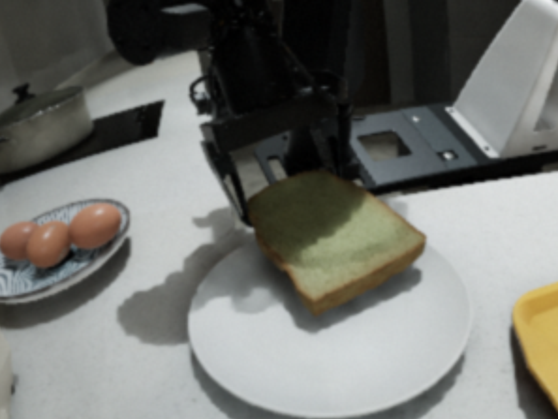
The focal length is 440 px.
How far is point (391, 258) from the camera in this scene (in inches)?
11.89

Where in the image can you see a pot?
[38, 136]

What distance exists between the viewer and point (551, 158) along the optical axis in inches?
23.62

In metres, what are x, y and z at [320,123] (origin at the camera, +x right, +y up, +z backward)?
(0.035, 0.073, -0.364)

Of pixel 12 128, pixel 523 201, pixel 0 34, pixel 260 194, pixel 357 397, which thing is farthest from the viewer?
pixel 0 34

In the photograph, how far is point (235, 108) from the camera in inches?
13.04

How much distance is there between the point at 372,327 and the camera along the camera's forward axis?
11.21 inches

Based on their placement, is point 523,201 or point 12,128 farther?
point 12,128

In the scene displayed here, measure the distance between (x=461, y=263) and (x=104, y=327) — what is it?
0.302 metres

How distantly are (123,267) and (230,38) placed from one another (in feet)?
0.782

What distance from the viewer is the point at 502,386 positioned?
0.232 m

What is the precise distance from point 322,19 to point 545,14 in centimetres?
29.3

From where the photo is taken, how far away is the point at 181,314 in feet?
1.088

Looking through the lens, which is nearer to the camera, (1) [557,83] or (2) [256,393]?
(2) [256,393]

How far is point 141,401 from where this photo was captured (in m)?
0.258

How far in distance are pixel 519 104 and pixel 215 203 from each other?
42.2cm

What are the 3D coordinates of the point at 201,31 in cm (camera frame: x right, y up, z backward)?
(-4.5, 11.4, -25.8)

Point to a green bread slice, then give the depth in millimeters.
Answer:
(320,230), 335 millimeters

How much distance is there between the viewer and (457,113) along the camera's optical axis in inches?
25.39

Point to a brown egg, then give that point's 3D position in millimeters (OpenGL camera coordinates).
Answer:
(55, 235), at (-221, -19, -394)
